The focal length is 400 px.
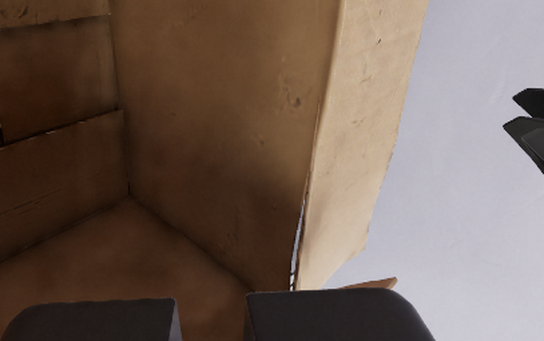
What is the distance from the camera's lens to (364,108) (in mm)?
222

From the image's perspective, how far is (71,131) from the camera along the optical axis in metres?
0.265

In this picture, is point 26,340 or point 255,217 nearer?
point 26,340

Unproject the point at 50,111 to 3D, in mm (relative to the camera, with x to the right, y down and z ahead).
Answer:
(-154, -41, 258)

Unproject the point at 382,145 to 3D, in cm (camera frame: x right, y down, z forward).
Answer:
(6.7, -1.6, 26.1)

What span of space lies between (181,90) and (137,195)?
135 mm

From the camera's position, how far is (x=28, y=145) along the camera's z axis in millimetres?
244

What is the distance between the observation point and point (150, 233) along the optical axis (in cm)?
30.7

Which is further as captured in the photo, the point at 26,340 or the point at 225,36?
the point at 225,36

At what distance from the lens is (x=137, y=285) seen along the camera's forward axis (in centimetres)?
26.2

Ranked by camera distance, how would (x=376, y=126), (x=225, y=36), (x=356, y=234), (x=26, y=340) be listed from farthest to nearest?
(x=356, y=234) → (x=376, y=126) → (x=225, y=36) → (x=26, y=340)

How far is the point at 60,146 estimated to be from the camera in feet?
0.866

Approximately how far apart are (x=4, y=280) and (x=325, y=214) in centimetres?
21.8

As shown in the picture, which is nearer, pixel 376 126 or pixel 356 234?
pixel 376 126

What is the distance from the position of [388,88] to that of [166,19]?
0.443ft

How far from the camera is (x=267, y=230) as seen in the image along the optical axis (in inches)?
9.65

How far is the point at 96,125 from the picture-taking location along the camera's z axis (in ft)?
0.919

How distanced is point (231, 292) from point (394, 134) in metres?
0.147

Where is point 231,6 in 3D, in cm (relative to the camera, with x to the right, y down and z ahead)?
(-2.0, -8.1, 19.2)

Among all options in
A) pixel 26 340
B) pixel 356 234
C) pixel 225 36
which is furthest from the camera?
pixel 356 234

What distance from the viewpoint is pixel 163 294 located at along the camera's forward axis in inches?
10.19

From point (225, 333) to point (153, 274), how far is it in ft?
0.219

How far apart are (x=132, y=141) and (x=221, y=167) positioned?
0.325 feet
